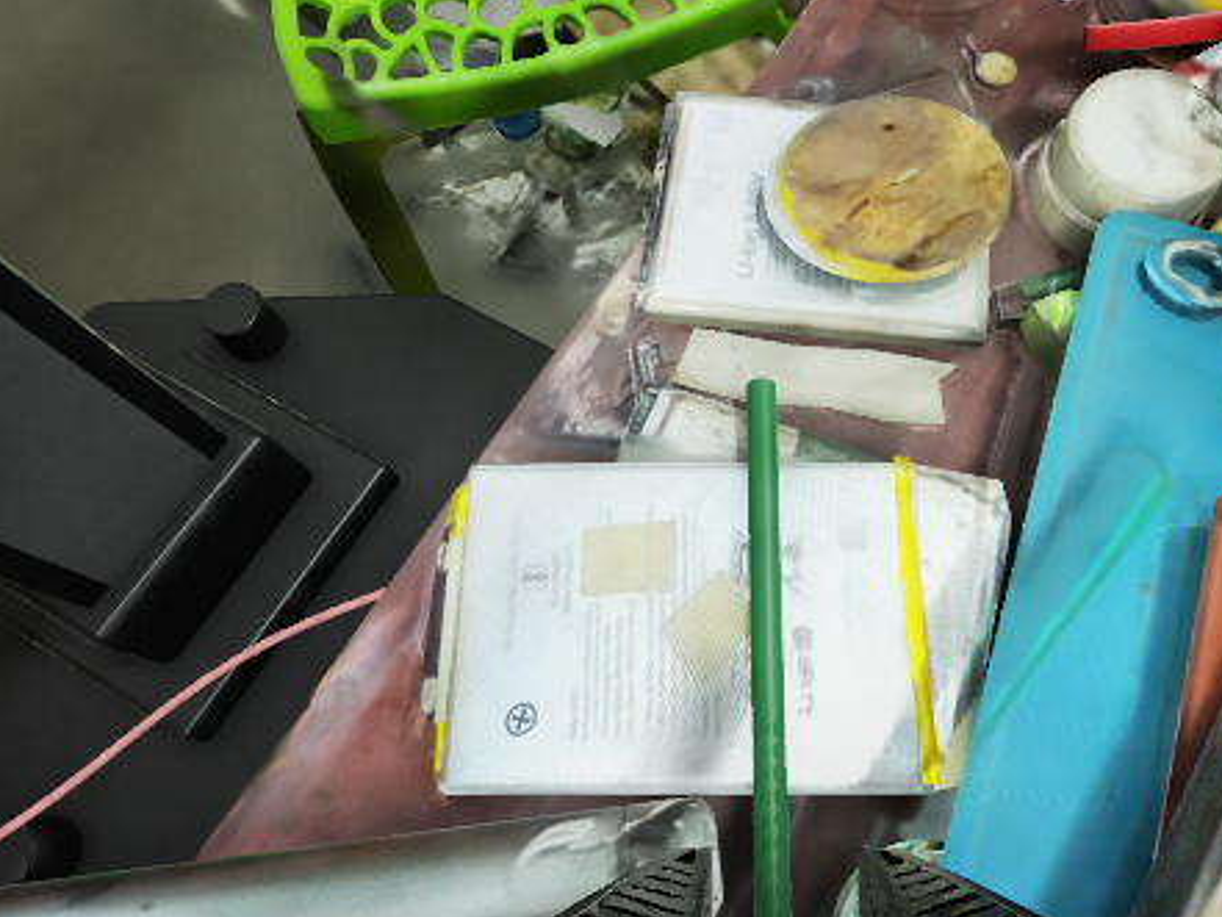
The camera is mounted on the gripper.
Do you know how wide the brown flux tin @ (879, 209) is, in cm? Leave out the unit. 5.7
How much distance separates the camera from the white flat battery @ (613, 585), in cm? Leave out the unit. 17.7
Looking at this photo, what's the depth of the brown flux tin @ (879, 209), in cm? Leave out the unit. 20.4
